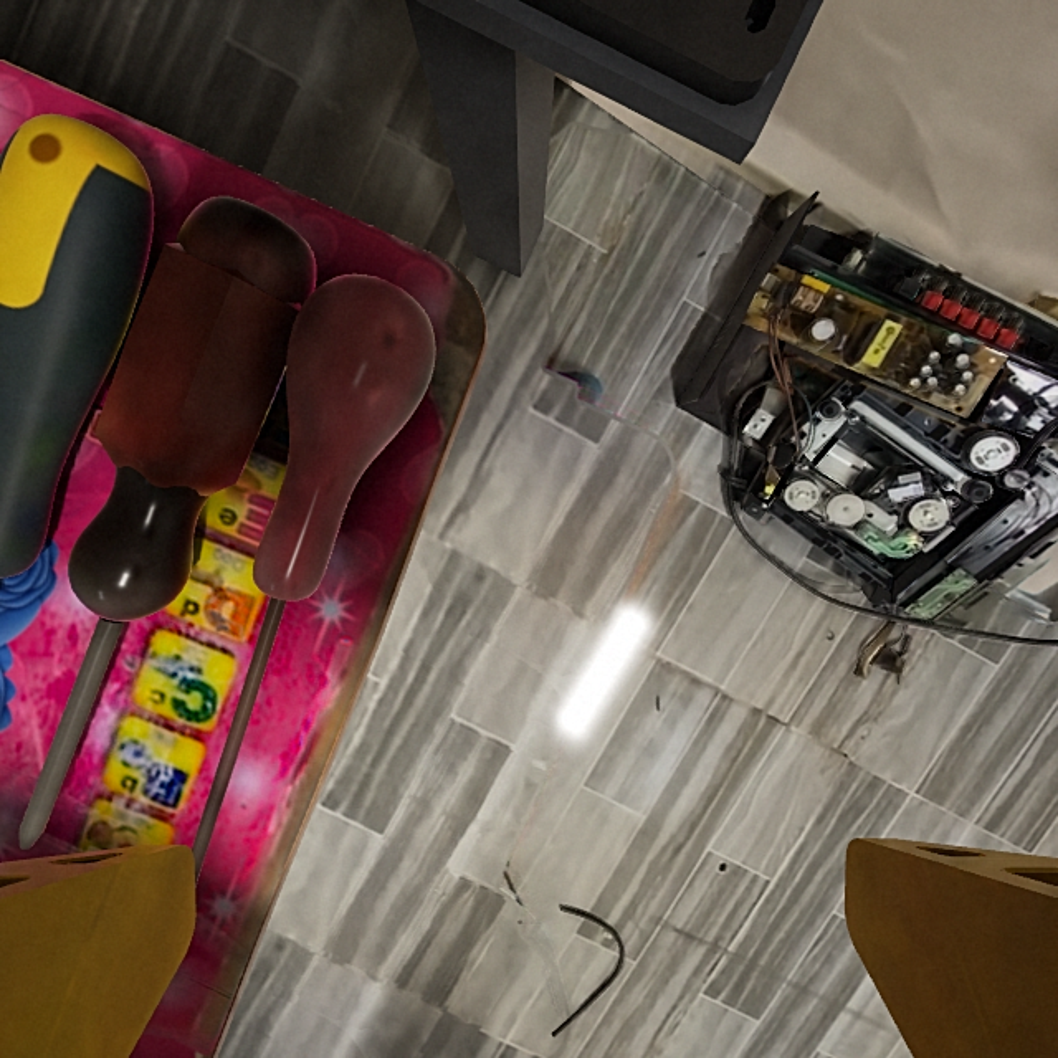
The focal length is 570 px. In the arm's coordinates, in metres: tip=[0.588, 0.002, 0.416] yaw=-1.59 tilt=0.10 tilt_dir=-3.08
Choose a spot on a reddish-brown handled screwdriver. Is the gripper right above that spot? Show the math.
Reddish-brown handled screwdriver: at (233, 268)
Going straight down, the gripper lands at: (524, 528)
Offset right in the picture ~ -0.071 m
Offset up in the picture ~ 0.107 m
Picture right, in the arm's axes = (cos(yaw), sin(yaw)) = (cos(-1.59), sin(-1.59)) = (-0.019, -1.000)
Picture up, in the arm's axes = (-sin(yaw), cos(yaw)) = (1.000, -0.019)
Move = offset right * picture right + offset up * picture up = -0.071 * (-0.019, -1.000) + 0.107 * (1.000, -0.019) = (0.108, 0.069) m
New position = tip + move = (0.588, 0.002) + (0.108, 0.069) = (0.696, 0.071) m
Length of the move = sqrt(0.108**2 + 0.069**2) = 0.128 m
Lined up (within 0.02 m)? 0.128 >= 0.02, so no
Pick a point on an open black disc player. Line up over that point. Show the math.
Open black disc player: at (967, 404)
Going straight down, the gripper lands at: (524, 528)
Offset right in the picture ~ 0.291 m
Offset up in the picture ~ 0.097 m
Picture right, in the arm's axes = (cos(yaw), sin(yaw)) = (cos(-1.59), sin(-1.59)) = (-0.019, -1.000)
Picture up, in the arm's axes = (-sin(yaw), cos(yaw)) = (1.000, -0.019)
Move = offset right * picture right + offset up * picture up = 0.291 * (-0.019, -1.000) + 0.097 * (1.000, -0.019) = (0.091, -0.293) m
New position = tip + move = (0.588, 0.002) + (0.091, -0.293) = (0.679, -0.291) m
Length of the move = sqrt(0.091**2 + (-0.293)**2) = 0.307 m
Lined up before the move (within 0.02 m)? 0.307 >= 0.02, so no
